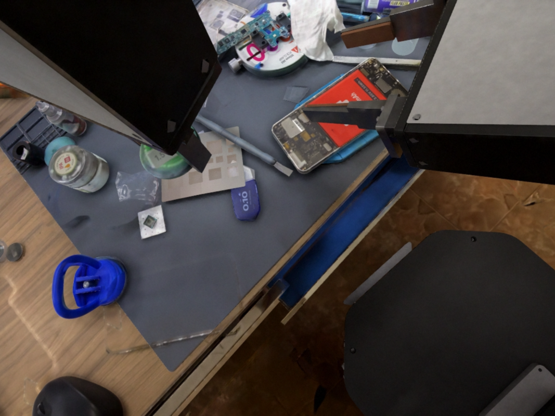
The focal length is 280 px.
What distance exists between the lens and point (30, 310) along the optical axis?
341 millimetres

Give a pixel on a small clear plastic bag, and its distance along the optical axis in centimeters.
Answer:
[144,186], 33.3 centimeters

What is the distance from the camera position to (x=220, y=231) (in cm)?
32.6

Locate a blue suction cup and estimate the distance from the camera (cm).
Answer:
(89, 281), 30.4 cm

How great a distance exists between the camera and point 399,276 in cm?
65.7

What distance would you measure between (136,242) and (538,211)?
47.51 inches

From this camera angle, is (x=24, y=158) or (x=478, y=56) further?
(x=24, y=158)

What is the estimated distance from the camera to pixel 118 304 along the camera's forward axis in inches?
12.84

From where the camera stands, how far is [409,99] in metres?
0.167

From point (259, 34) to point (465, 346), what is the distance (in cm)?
71.8

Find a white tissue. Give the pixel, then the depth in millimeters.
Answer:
[311, 41], 340 millimeters

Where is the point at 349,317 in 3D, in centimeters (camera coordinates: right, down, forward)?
(16.8, 25.6, 65.2)

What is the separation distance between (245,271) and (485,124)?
0.814 feet

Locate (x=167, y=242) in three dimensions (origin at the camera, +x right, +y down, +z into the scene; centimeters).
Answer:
(-13.0, 4.0, 33.3)

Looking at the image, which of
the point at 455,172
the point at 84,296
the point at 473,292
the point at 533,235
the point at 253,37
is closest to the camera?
the point at 455,172

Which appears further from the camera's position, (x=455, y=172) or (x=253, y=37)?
(x=253, y=37)

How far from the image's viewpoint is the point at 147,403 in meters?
0.297

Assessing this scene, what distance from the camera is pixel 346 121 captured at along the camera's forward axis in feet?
0.738

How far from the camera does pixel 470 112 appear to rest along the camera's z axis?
0.142 meters

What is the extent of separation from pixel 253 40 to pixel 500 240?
67.8 cm
